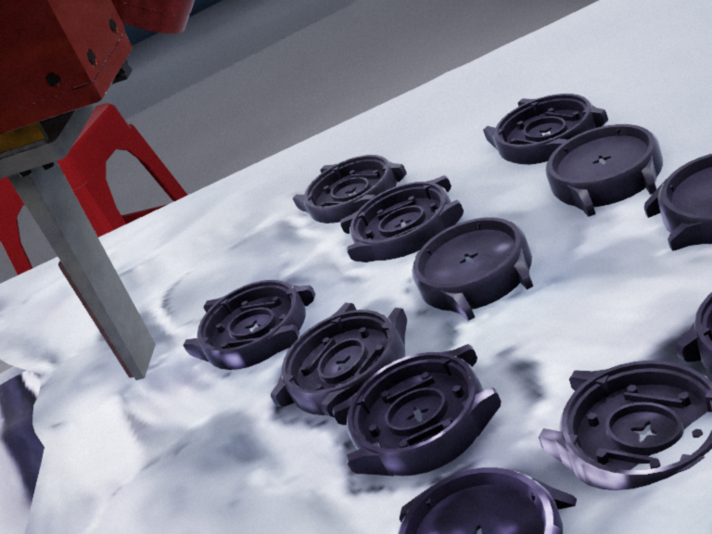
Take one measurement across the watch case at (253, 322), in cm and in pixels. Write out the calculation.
True span: about 6.0 cm
Edge pixels: (186, 351), (314, 298)
Span in the image = sqrt((314 - 186)^2 + (351 - 298)^2) = 139 px
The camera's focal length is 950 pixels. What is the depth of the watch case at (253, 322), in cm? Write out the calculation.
Distance = focal length * true span / span in the image = 950 * 6.0 / 139 = 41.0 cm
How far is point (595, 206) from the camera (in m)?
0.395
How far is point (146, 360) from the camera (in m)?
0.354
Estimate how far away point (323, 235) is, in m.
0.461
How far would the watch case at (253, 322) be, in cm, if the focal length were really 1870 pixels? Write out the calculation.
Distance = focal length * true span / span in the image = 1870 * 6.0 / 139 = 80.7 cm
